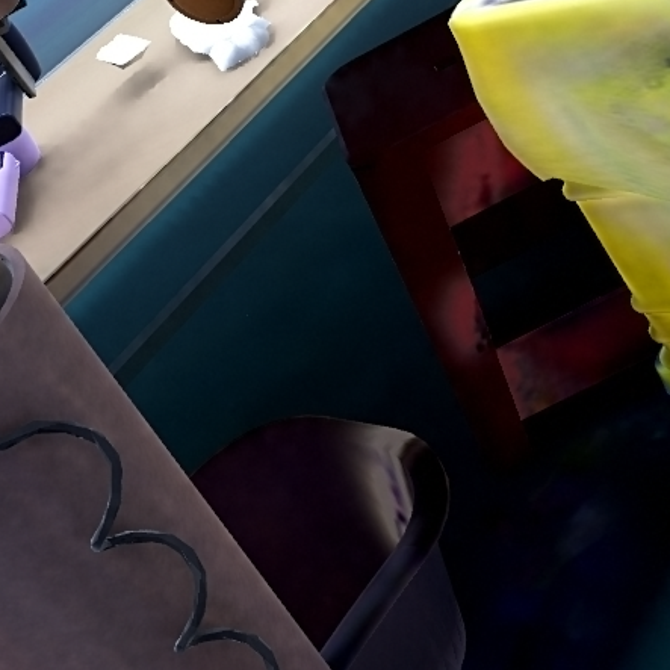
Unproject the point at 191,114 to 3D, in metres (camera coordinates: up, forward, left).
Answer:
(0.191, 1.103, 0.124)

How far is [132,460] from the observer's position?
0.701 m

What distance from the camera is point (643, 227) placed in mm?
1053

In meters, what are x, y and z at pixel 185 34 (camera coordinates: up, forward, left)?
(0.288, 1.221, 0.143)

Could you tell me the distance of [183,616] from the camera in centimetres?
72.0

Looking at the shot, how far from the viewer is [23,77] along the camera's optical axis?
1.062m

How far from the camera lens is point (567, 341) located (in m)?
1.556

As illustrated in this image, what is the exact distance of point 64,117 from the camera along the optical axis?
1262mm

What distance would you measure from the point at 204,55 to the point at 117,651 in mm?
669

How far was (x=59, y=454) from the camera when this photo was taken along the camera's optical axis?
65.7cm

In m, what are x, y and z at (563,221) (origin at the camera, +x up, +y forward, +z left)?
(0.165, 1.863, -0.332)

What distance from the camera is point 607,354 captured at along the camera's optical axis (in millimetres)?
1571

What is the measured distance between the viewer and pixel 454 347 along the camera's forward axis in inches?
60.77
